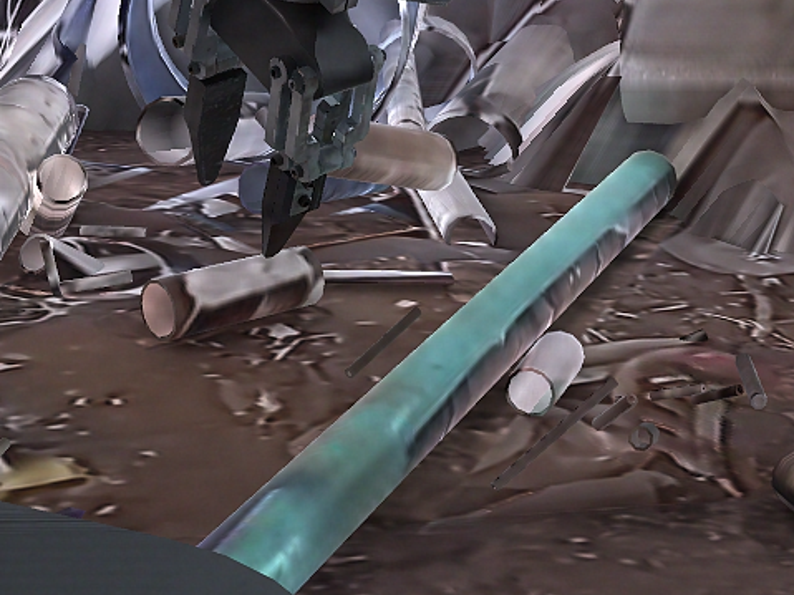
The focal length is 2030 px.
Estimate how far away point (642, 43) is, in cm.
104.4
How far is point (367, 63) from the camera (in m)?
0.761
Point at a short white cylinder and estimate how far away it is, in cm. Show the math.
Position in the image: (551, 353)
Edges: (524, 356), (565, 389)
Size in pixels = √((565 - 524)² + (389 - 356)²) = 53 px
Actual size ≈ 2.1 cm
Depth = focal length · actual size / size in pixels = 2030 · 2.1 / 53 = 80.4 cm
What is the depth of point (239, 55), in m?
0.790
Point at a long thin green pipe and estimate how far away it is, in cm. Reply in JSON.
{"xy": [297, 504], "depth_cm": 62.8}
